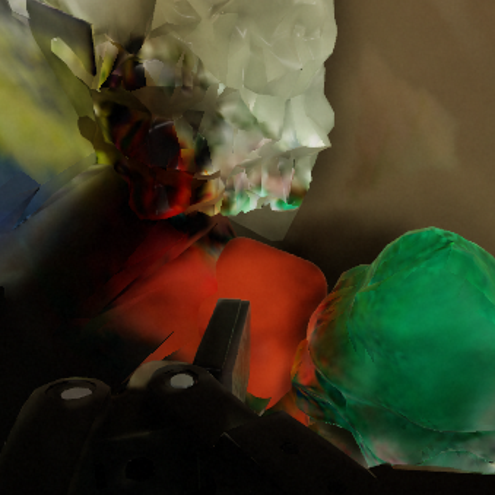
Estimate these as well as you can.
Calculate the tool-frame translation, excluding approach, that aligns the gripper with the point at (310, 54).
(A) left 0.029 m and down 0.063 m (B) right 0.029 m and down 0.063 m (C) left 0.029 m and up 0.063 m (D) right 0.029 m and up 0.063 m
(C)
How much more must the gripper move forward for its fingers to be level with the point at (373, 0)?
0.016 m
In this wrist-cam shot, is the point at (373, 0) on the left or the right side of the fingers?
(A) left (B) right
(A)
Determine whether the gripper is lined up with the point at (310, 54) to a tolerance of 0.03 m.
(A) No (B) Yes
(A)
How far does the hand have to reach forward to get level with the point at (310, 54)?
0.010 m
